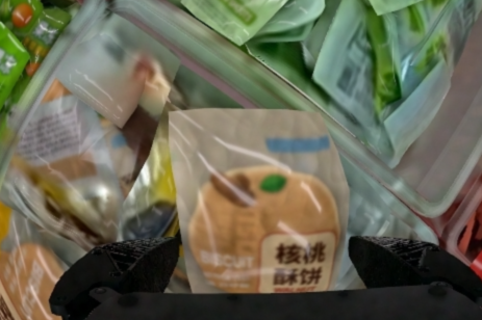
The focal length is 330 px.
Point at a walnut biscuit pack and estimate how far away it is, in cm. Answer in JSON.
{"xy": [282, 216], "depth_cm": 16.4}
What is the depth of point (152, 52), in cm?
17.4
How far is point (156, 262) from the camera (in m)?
0.137
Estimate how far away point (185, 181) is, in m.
0.171
